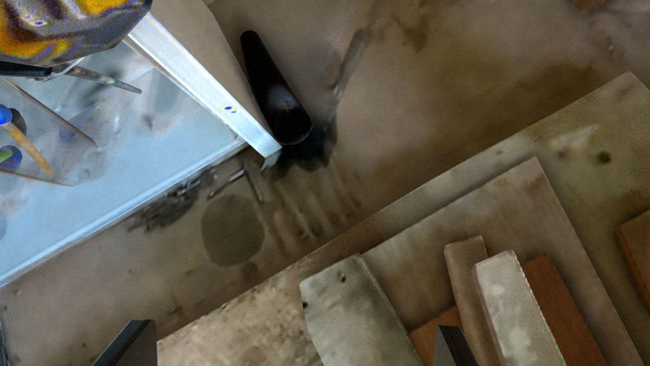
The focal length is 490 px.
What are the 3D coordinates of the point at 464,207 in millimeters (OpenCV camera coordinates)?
(90, 16, 314)

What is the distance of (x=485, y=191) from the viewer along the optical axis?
0.314 m

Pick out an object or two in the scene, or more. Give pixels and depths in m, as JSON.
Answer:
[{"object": "black tapered cylinder", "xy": [261, 79], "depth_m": 0.395}, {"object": "weathered board", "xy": [343, 318], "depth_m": 0.292}]

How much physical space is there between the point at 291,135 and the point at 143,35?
0.159 m

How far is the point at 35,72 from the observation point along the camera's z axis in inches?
11.66

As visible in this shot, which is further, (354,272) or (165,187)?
(165,187)

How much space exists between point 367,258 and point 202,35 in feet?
0.623

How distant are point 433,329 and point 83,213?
0.315 m

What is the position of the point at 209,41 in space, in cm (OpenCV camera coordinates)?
(-8.3, -10.1, 34.8)

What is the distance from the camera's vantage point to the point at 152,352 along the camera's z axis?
146 millimetres

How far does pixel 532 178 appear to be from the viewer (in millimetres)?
309

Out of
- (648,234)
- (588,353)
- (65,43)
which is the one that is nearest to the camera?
(65,43)

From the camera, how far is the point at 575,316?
0.267m

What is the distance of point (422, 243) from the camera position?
0.315 meters

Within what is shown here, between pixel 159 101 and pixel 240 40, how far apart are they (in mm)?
92

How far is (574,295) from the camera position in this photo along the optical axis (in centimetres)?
28.6

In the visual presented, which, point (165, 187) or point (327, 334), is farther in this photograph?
point (165, 187)

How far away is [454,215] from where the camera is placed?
0.315 meters
